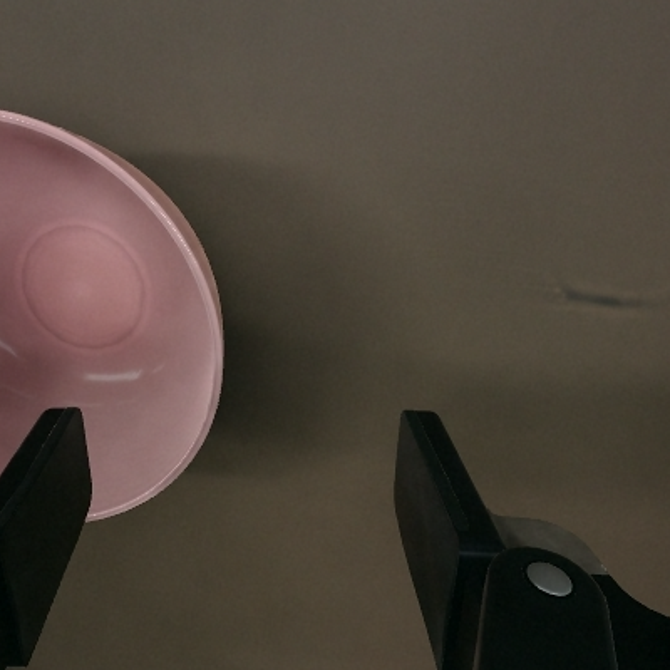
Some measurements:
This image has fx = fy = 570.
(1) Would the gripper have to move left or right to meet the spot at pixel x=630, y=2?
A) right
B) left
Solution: A
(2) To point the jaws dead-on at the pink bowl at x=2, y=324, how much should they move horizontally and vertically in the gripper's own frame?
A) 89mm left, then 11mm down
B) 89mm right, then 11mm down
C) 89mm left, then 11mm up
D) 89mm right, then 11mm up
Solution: A
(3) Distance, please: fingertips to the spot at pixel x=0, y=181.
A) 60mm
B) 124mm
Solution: B
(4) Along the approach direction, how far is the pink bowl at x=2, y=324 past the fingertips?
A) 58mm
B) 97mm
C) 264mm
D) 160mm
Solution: B
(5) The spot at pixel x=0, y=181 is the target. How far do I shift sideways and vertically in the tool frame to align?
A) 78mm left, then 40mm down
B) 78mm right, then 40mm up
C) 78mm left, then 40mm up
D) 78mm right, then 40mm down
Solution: C
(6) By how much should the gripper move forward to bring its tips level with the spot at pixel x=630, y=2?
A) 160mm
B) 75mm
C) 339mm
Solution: B
